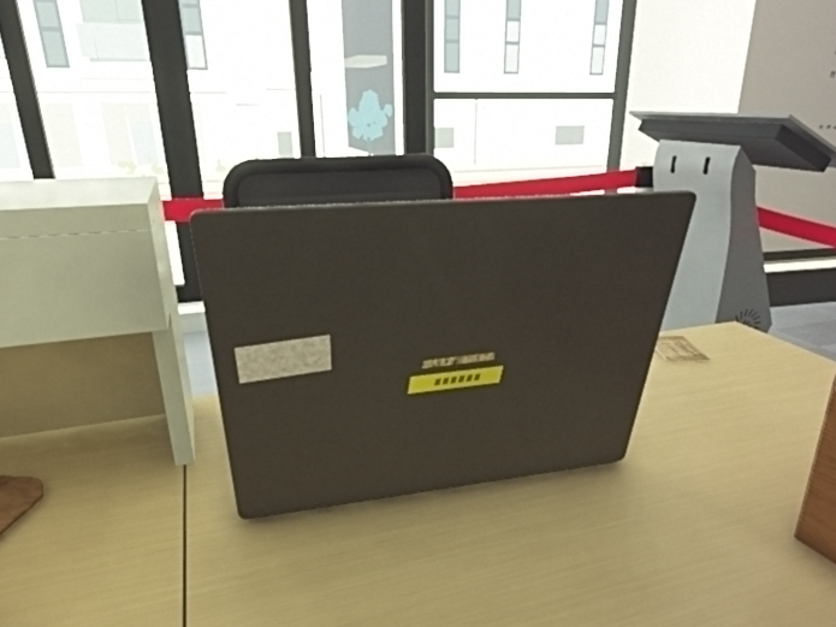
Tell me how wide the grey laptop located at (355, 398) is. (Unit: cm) 32.4 cm
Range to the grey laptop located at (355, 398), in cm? 44.7 cm
